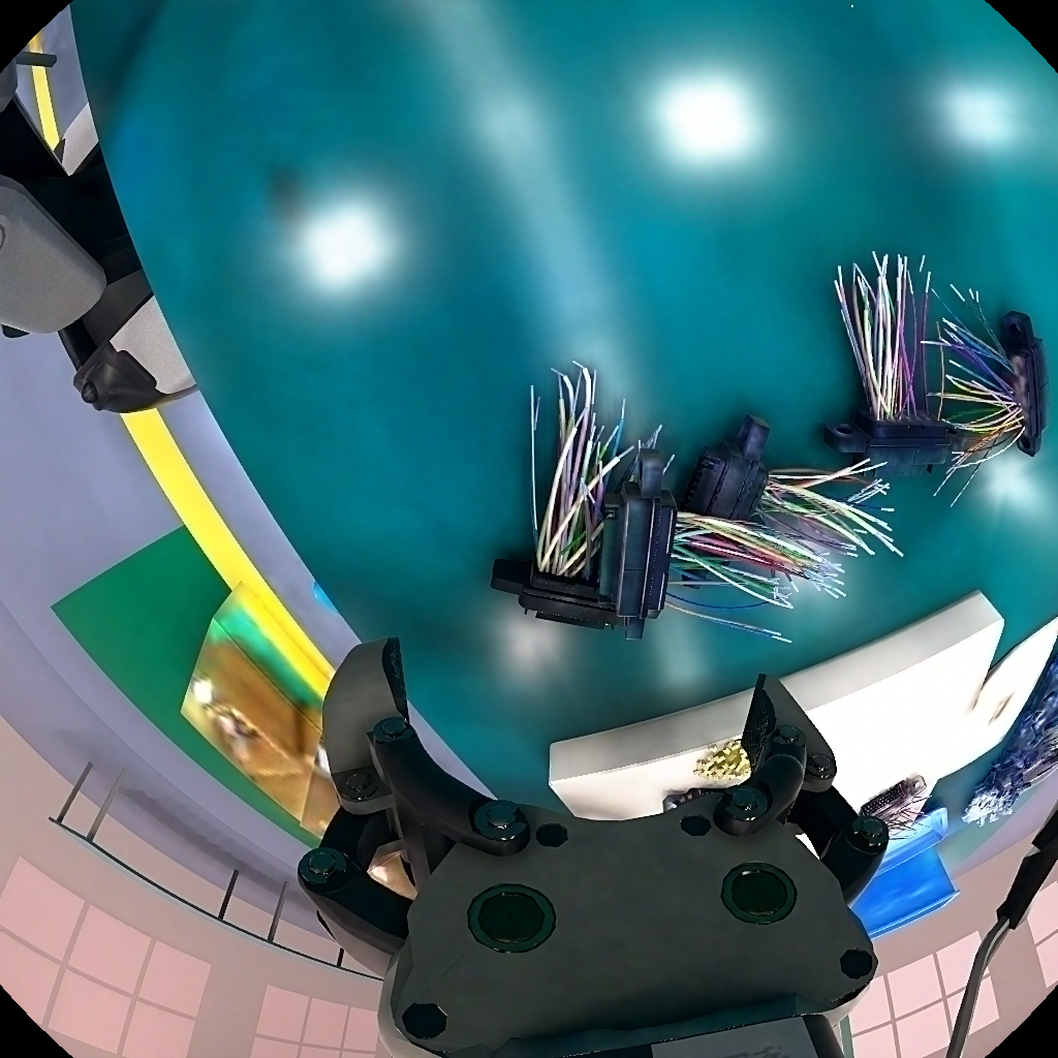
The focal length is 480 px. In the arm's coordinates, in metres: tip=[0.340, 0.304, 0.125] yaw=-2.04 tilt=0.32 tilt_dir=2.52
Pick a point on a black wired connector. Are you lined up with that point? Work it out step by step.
Black wired connector: pixel (559, 584)
Spot straight below the gripper: (571, 536)
Error right in the picture ≈ -0.005 m
Error up in the picture ≈ -0.023 m
Picture right, in the arm's axes = (cos(yaw), sin(yaw)) = (cos(-2.04), sin(-2.04)) = (-0.452, -0.892)
Picture up, in the arm's axes = (-sin(yaw), cos(yaw)) = (0.892, -0.452)
Move = error right × picture right + error up × picture up = -0.005 × (-0.452, -0.892) + (-0.023) × (0.892, -0.452) = (-0.018, 0.015) m
New position = tip + move = (0.340, 0.304) + (-0.018, 0.015) = (0.322, 0.319) m
Length of the move = √((-0.018)² + 0.015²) = 0.023 m
Lined up (within 0.02 m)? 0.023 ≥ 0.02, so no
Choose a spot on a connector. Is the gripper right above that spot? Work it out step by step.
Connector: pixel (720, 479)
Spot straight below the gripper: (571, 536)
Error right in the picture ≈ 0.066 m
Error up in the picture ≈ 0.037 m
Picture right, in the arm's axes = (cos(yaw), sin(yaw)) = (cos(-2.04), sin(-2.04)) = (-0.452, -0.892)
Picture up, in the arm's axes = (-sin(yaw), cos(yaw)) = (0.892, -0.452)
Move = error right × picture right + error up × picture up = 0.066 × (-0.452, -0.892) + 0.037 × (0.892, -0.452) = (0.003, -0.076) m
New position = tip + move = (0.340, 0.304) + (0.003, -0.076) = (0.343, 0.228) m
Length of the move = √(0.003² + (-0.076)²) = 0.076 m
Lined up (within 0.02 m)? 0.076 ≥ 0.02, so no
